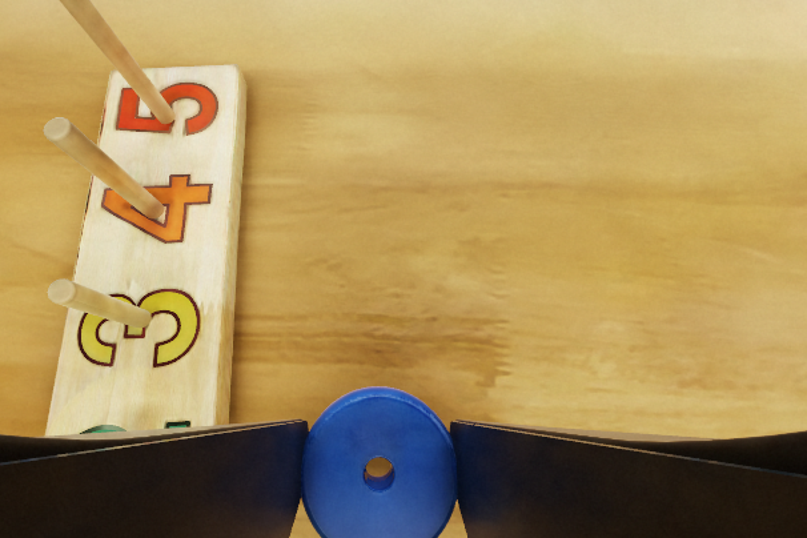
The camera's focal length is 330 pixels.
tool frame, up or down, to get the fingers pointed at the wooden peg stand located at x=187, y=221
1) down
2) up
2) up
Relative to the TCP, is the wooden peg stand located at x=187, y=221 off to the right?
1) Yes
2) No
2) No
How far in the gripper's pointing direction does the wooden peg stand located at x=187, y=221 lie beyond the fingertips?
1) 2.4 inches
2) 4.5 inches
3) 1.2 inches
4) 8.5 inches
1) 2.4 inches
